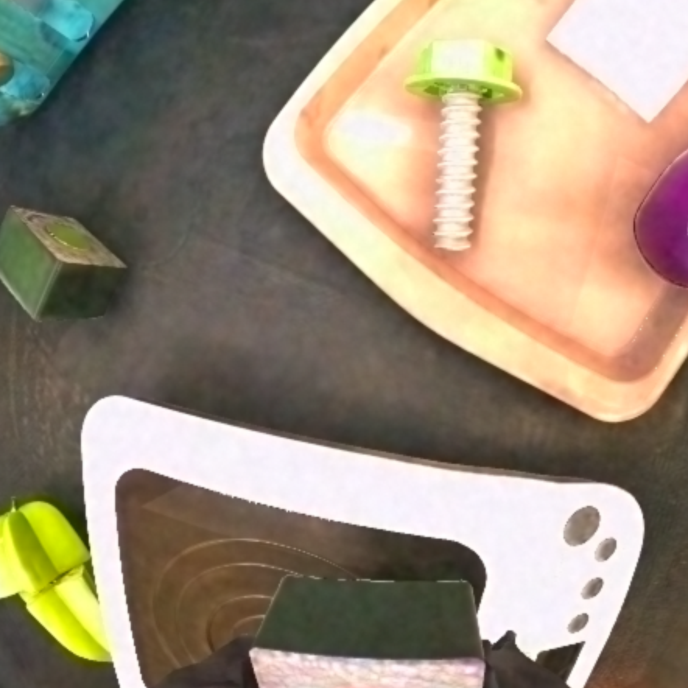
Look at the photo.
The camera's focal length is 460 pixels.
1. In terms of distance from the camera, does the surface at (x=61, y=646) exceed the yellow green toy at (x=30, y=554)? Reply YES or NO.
YES
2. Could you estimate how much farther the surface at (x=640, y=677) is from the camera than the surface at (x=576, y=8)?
approximately 2.5 centimeters
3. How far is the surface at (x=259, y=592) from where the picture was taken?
approximately 12.2 centimeters
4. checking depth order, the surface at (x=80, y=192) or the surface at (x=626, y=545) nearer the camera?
the surface at (x=626, y=545)
